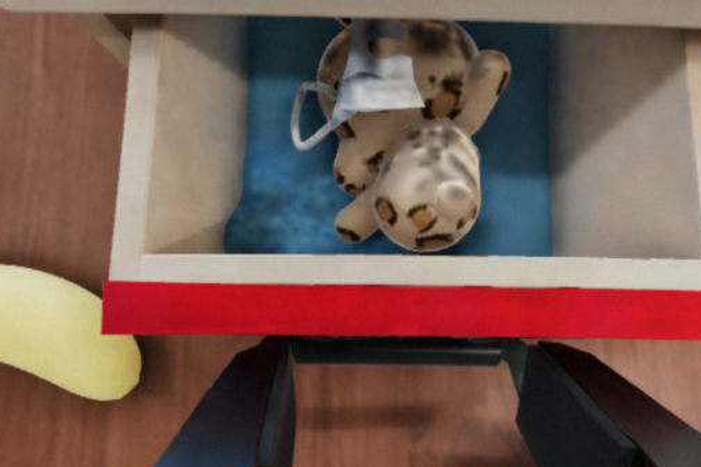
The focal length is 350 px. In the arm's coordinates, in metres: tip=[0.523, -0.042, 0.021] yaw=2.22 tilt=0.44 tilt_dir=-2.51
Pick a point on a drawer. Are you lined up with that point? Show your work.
Drawer: pixel (665, 158)
Spot straight below the gripper: (401, 362)
Error right in the image ≈ 0.052 m
Error up in the image ≈ 0.047 m
Image right, in the arm's axes = (cos(yaw), sin(yaw)) = (cos(2.22), sin(2.22)) = (-0.605, 0.797)
Image up, in the arm's axes = (-sin(yaw), cos(yaw)) = (-0.797, -0.605)
Move = error right × image right + error up × image up = 0.052 × (-0.605, 0.797) + 0.047 × (-0.797, -0.605) = (-0.069, 0.013) m
New position = tip + move = (0.523, -0.042) + (-0.069, 0.013) = (0.454, -0.029) m
Distance to move = √((-0.069)² + 0.013²) = 0.070 m
Lined up (within 0.02 m)? 0.070 ≥ 0.02, so no
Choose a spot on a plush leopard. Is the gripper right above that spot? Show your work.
Plush leopard: pixel (436, 100)
Spot straight below the gripper: (401, 362)
Error right in the image ≈ 0.008 m
Error up in the image ≈ 0.067 m
Image right, in the arm's axes = (cos(yaw), sin(yaw)) = (cos(2.22), sin(2.22)) = (-0.605, 0.797)
Image up, in the arm's axes = (-sin(yaw), cos(yaw)) = (-0.797, -0.605)
Move = error right × image right + error up × image up = 0.008 × (-0.605, 0.797) + 0.067 × (-0.797, -0.605) = (-0.058, -0.034) m
New position = tip + move = (0.523, -0.042) + (-0.058, -0.034) = (0.465, -0.076) m
Distance to move = √((-0.058)² + (-0.034)²) = 0.067 m
Lined up (within 0.02 m)? 0.067 ≥ 0.02, so no
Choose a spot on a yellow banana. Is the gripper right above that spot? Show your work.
Yellow banana: pixel (49, 340)
Spot straight below the gripper: (401, 362)
Error right in the image ≈ -0.115 m
Error up in the image ≈ 0.003 m
Image right, in the arm's axes = (cos(yaw), sin(yaw)) = (cos(2.22), sin(2.22)) = (-0.605, 0.797)
Image up, in the arm's axes = (-sin(yaw), cos(yaw)) = (-0.797, -0.605)
Move = error right × image right + error up × image up = -0.115 × (-0.605, 0.797) + 0.003 × (-0.797, -0.605) = (0.067, -0.093) m
New position = tip + move = (0.523, -0.042) + (0.067, -0.093) = (0.590, -0.135) m
Distance to move = √(0.067² + (-0.093)²) = 0.115 m
Lined up (within 0.02 m)? 0.115 ≥ 0.02, so no
